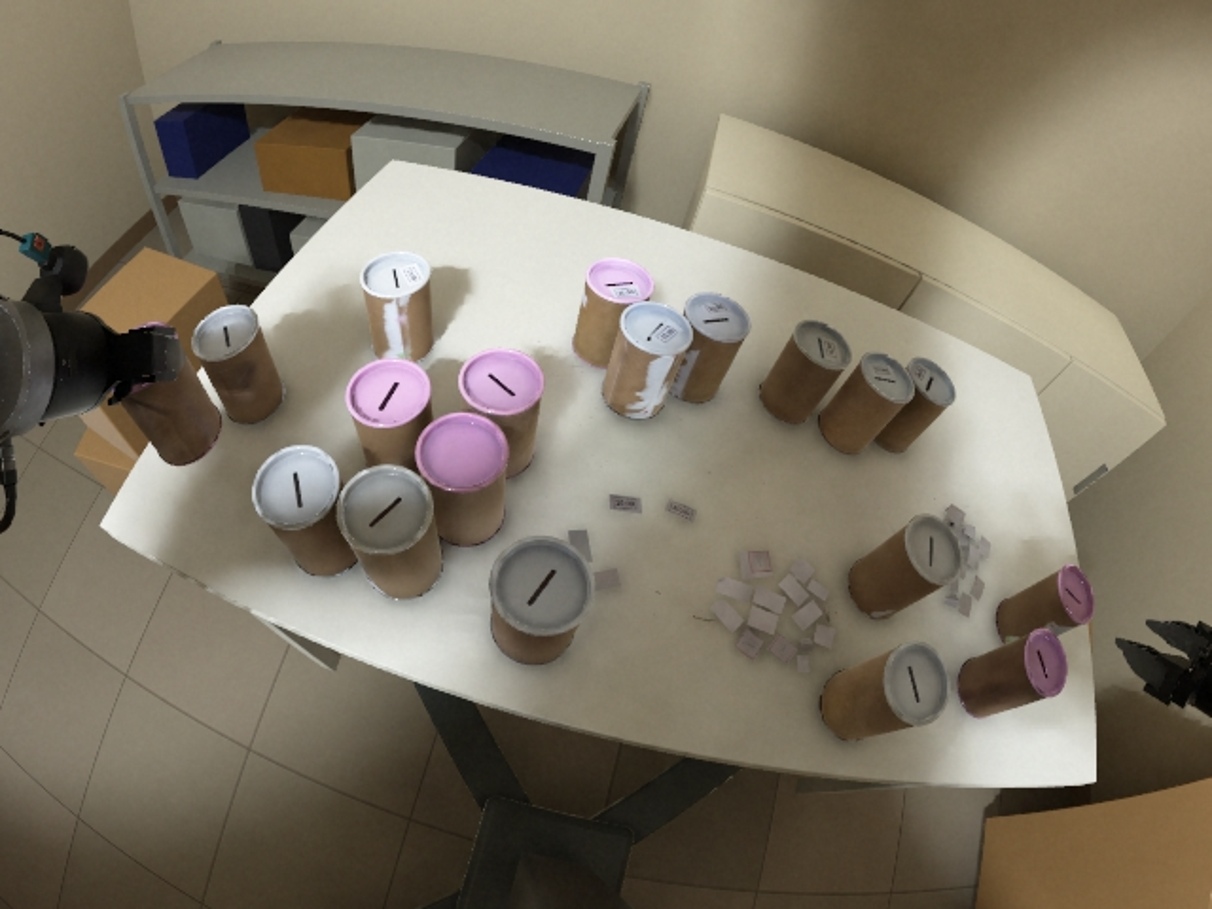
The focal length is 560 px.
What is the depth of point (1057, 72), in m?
0.825
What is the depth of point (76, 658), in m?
0.883
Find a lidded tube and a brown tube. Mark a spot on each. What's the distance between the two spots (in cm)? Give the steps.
Lidded tube: at (798, 385), depth ≈ 59.0 cm
Brown tube: at (400, 569), depth ≈ 39.4 cm
Offset across the image ≈ 39.7 cm
Depth offset = 59.0 - 39.4 = 19.6 cm
Straight-line distance = √(offset across the image² + depth offset²) = √(39.7² + 19.6²) = 44.3 cm
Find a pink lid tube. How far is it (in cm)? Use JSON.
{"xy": [985, 694], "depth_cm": 45.0}
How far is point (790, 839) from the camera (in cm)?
102.2
